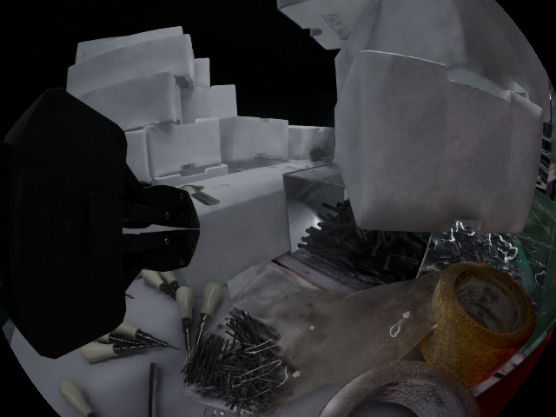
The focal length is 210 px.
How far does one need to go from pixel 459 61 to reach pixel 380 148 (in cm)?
7.9

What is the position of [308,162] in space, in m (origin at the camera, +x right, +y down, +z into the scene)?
(0.090, -0.134, 0.594)

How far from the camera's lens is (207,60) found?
0.48 meters

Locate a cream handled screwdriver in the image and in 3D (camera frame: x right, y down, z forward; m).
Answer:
(188, 294), at (-0.105, 0.100, 0.212)

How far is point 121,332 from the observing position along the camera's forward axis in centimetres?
15.1

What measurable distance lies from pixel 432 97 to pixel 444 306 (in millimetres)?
124

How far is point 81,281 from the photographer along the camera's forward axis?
0.136 feet

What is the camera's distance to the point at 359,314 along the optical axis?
0.507 ft

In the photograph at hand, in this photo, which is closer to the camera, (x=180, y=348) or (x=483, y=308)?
(x=483, y=308)

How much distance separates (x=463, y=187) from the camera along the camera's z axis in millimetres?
92

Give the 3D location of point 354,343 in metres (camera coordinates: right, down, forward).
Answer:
(0.059, 0.105, 0.130)

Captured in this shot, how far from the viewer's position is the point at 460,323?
0.07 metres

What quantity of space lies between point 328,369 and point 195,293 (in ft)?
0.59

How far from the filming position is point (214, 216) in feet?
0.74

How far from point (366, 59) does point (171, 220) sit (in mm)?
153

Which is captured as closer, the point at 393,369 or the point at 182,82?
the point at 393,369

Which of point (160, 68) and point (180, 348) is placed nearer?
point (180, 348)

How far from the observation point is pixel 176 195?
0.440 feet
